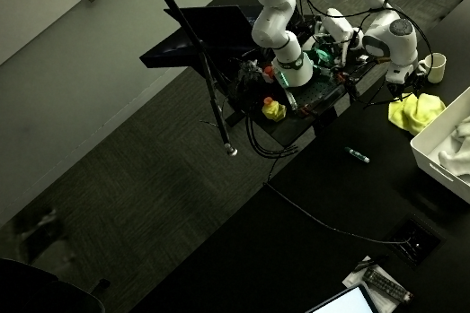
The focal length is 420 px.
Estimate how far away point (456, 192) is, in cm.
149.5
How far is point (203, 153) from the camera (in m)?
3.015
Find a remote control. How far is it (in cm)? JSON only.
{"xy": [369, 277], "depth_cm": 144.6}
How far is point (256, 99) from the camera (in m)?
2.003
